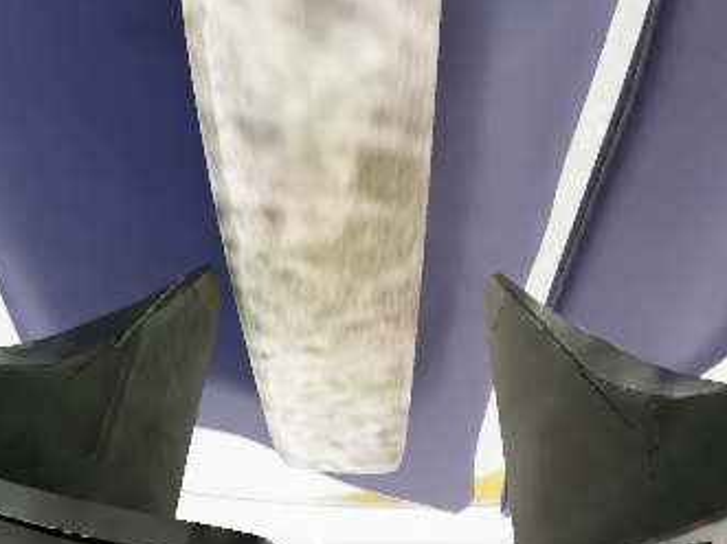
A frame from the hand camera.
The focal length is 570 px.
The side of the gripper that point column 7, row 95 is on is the left.
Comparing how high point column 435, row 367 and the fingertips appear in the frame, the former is lower.
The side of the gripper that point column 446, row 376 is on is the right.
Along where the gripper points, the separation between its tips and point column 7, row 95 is 0.04 meters.
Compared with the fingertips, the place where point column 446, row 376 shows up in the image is lower.
